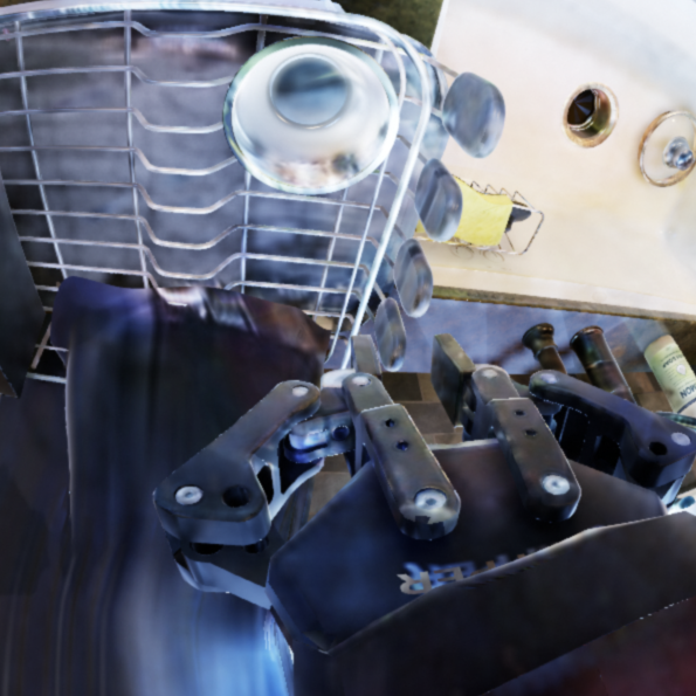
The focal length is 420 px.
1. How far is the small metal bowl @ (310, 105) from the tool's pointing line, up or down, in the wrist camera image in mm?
You need 119 millimetres up.
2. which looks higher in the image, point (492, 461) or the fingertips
The fingertips are higher in the image.
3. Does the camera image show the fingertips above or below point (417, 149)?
In the camera image, the fingertips are below point (417, 149).
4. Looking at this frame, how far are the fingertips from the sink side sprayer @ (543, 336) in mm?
The gap is 419 millimetres.
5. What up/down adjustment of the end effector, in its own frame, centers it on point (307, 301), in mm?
The gripper should go 56 millimetres down.
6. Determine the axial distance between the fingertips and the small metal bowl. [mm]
127 millimetres.
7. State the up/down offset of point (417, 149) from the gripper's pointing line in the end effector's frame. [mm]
Target offset 87 millimetres up.
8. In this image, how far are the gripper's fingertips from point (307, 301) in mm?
The fingertips are 269 millimetres from point (307, 301).
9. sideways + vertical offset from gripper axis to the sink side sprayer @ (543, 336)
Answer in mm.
Move 263 millimetres right and 121 millimetres down.
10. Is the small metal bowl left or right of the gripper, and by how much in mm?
Should be 36 millimetres left.
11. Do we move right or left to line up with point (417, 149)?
Right.
